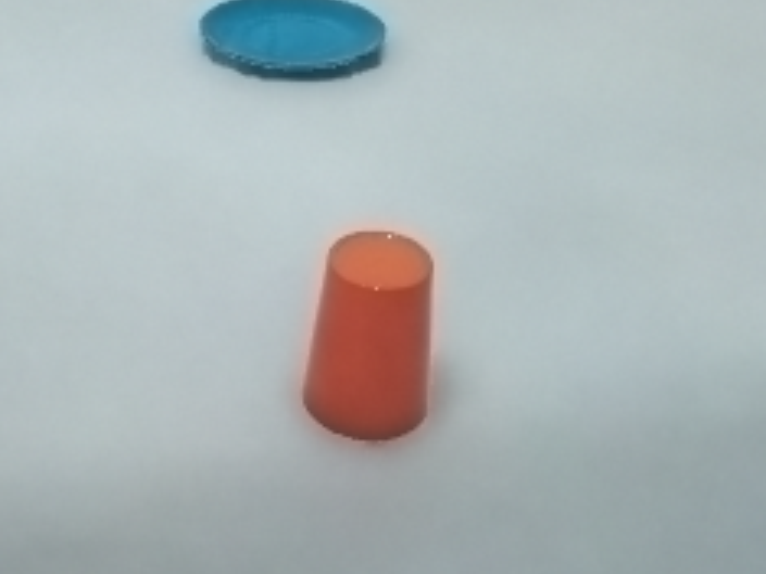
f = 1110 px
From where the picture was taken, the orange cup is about thirty-two centimetres away.
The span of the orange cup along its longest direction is six centimetres.
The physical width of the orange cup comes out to four centimetres.
